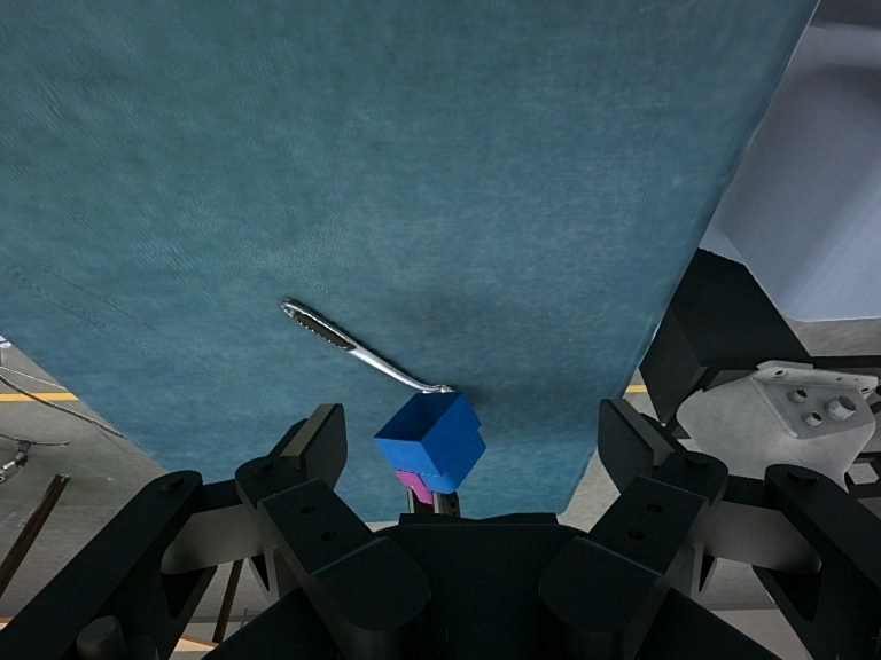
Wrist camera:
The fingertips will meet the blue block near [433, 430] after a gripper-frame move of 2.3 centimeters to the left, 8.9 centimeters down and 17.1 centimeters forward.
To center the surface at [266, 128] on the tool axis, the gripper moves 14.2 centimeters to the left and 13.4 centimeters up.
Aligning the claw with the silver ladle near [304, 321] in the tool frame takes 16.1 centimeters to the left and 2.9 centimeters down.
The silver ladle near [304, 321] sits 33.2 centimeters from the gripper's fingertips.
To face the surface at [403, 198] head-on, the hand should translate 5.0 centimeters to the left and 8.8 centimeters up.
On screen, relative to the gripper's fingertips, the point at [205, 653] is lower.
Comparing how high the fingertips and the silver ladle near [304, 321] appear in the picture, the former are lower.
